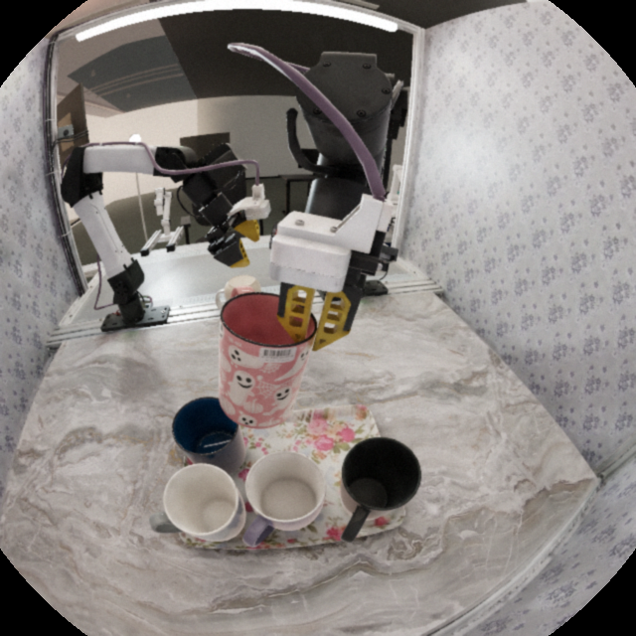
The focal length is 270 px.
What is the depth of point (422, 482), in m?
0.326
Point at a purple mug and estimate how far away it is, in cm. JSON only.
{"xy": [280, 493], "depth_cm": 30.1}
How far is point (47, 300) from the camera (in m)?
0.512
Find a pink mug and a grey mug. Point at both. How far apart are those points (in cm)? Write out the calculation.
Pink mug: at (265, 367), depth ≈ 21.1 cm
Grey mug: at (193, 503), depth ≈ 25.1 cm
Offset in the image plane ≈ 21.7 cm
Depth offset = 25.1 - 21.1 = 4.0 cm
Distance = √(offset in the image plane² + depth offset²) = √(21.7² + 4.0²) = 22.1 cm
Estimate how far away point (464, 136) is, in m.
0.573
